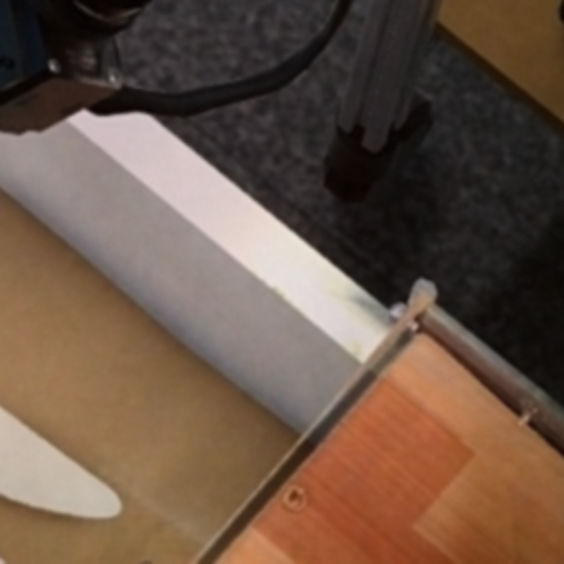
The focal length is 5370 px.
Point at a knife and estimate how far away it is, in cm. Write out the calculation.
Location: (20, 461)
Opposite edges: (16, 500), (55, 448)
Apparent size = √((55 − 16)² + (500 − 448)²) = 65 px
Physical size ≈ 2.0 cm
Distance from the camera = focal length × physical size / apparent size = 5370 × 2.0 / 65 = 165.2 cm
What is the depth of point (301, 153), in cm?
213.4
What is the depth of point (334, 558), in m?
1.53
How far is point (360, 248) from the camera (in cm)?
212.1
